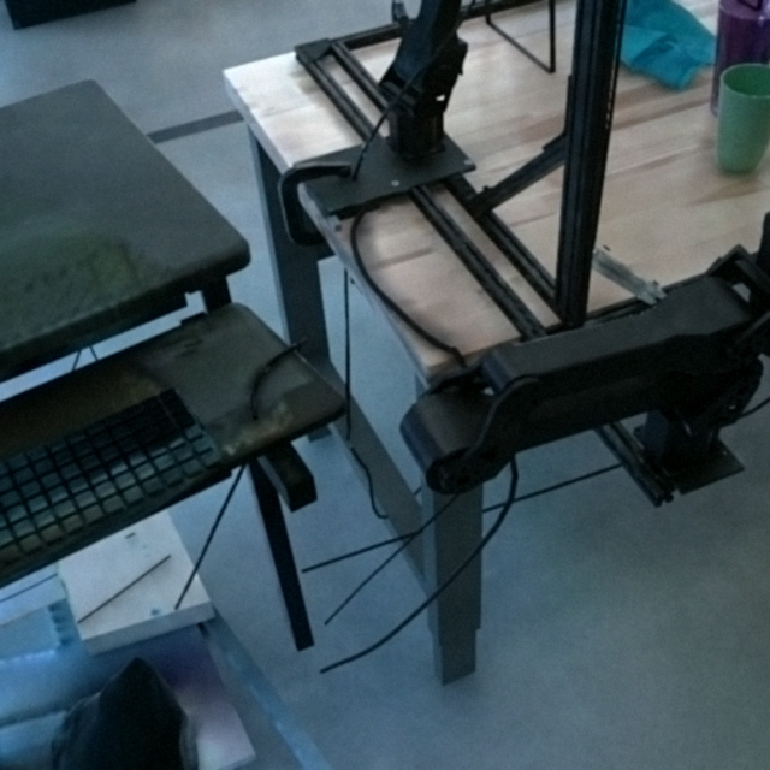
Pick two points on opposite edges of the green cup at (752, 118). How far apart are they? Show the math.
Real size: about 13.8 cm
Edge pixels: (748, 174), (757, 63)
Size in the image = sqrt((757 - 748)^2 + (174 - 63)^2) = 111 px
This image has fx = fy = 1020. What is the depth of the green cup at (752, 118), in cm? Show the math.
Depth = focal length * real size / size in the image = 1020 * 13.8 / 111 = 126.8 cm
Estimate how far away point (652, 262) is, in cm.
123.7
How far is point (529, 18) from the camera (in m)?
1.70
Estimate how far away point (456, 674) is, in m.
1.73
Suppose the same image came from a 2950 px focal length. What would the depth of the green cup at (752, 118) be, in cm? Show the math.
Depth = focal length * real size / size in the image = 2950 * 13.8 / 111 = 366.8 cm
